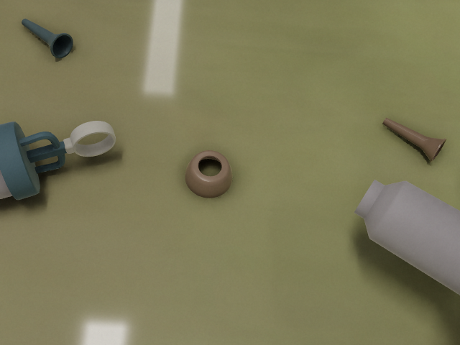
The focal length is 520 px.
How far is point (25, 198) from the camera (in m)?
0.390
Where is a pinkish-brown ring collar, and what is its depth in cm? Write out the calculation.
Pixel: (210, 190)
Endpoints: (192, 158), (225, 191)
Size in the image = √((225 - 192)² + (191 - 158)²) = 47 px
Physical size ≈ 3.7 cm
Distance from the camera = focal length · physical size / size in the image = 520 · 3.7 / 47 = 40.9 cm
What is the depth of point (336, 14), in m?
0.522
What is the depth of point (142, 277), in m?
0.370
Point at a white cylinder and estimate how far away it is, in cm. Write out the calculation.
Pixel: (429, 229)
Endpoints: (403, 259), (440, 199)
Size in the image = √((440 - 403)² + (259 - 199)²) = 70 px
Physical size ≈ 4.4 cm
Distance from the camera = focal length · physical size / size in the image = 520 · 4.4 / 70 = 32.7 cm
